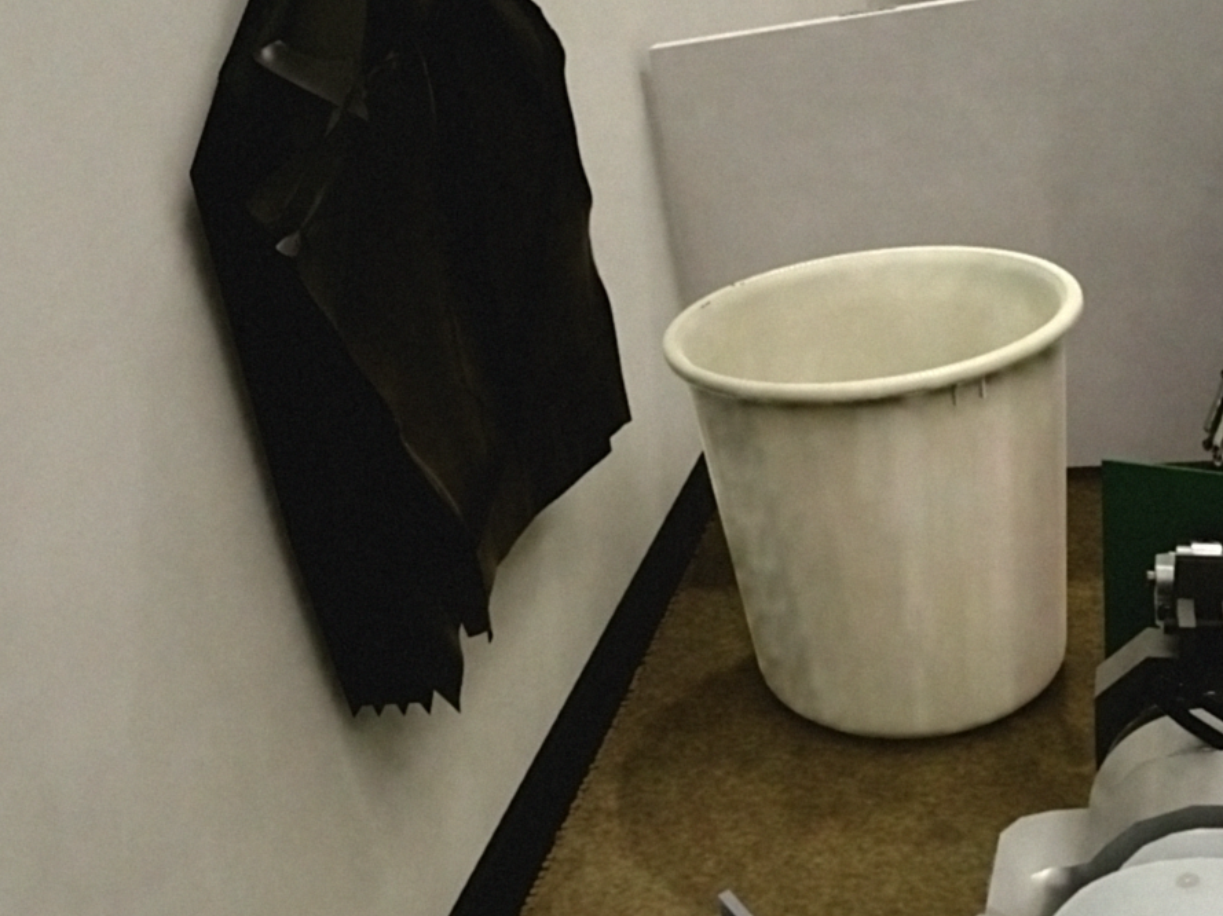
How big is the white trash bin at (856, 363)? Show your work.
Real size ≈ 34.1 cm
Edge pixels: (872, 250), (872, 736)
Size in pixels = 736 - 250 = 486 px
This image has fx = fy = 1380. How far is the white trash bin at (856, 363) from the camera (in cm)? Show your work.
Distance from the camera = focal length * real size / size in pixels = 1380 * 34.1 / 486 = 96.8 cm
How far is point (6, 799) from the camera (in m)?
0.45
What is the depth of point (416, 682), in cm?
62.8
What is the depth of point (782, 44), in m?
1.10
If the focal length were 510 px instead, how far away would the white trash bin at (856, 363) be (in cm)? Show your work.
Distance from the camera = focal length * real size / size in pixels = 510 * 34.1 / 486 = 35.8 cm
